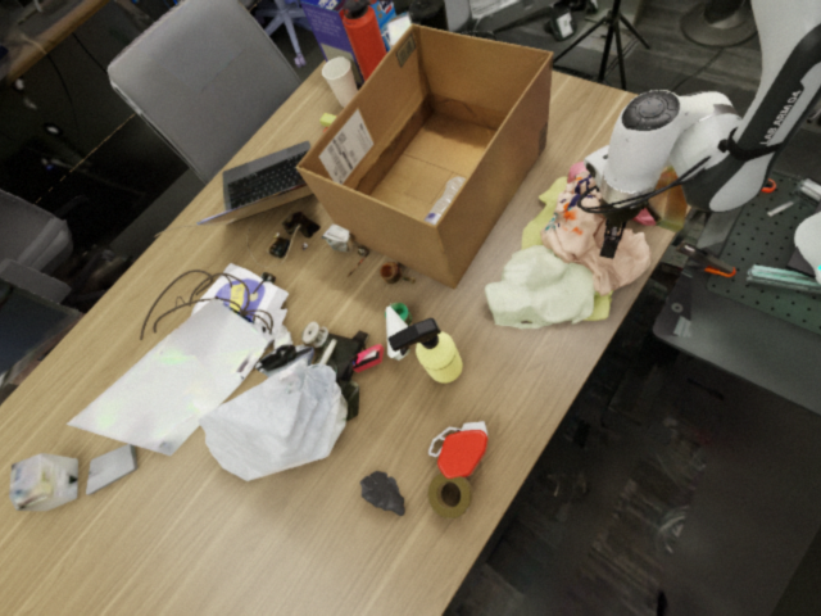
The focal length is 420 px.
What is the width of the cardboard box seen at (423,113)? roughly 437 millimetres
Can you estimate how far the cardboard box seen at (423,113) is from the white sheet seen at (172,410)? Somewhere around 999 millimetres.
Is the white sheet farther from the camera than the laptop seen at (246,198), or is it the other way around? The laptop is the farther one.
How do the plastic bag seen at (254,427) and the cardboard box seen at (423,113) compare, which is closer to the camera? That would be the plastic bag.
How far is the white cup from me, looking through this camera? Around 1254 millimetres.
